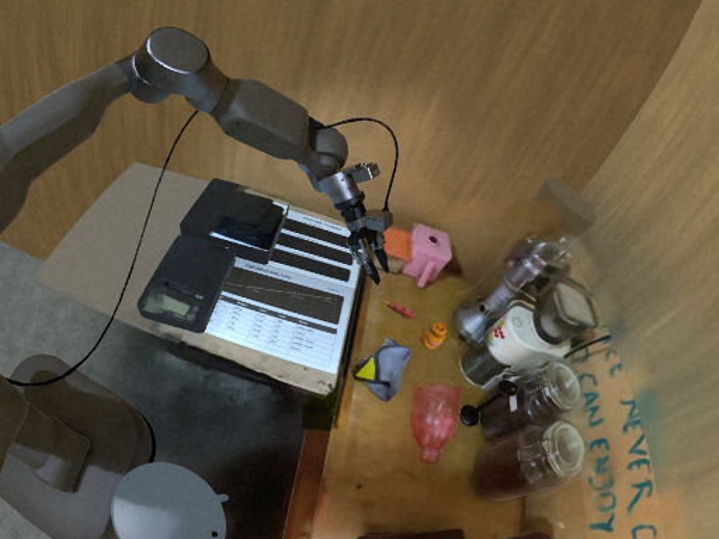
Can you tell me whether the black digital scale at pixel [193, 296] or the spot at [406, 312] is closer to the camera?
The black digital scale at pixel [193, 296].

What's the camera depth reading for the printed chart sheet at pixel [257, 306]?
25.3 inches.

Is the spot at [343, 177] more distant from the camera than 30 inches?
No.

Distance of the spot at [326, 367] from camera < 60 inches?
Yes.

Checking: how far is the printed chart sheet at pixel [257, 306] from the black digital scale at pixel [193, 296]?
5.2 inches.

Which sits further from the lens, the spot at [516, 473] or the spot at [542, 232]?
The spot at [542, 232].

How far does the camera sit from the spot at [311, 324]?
25.8 inches.

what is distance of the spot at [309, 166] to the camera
24.5 inches.

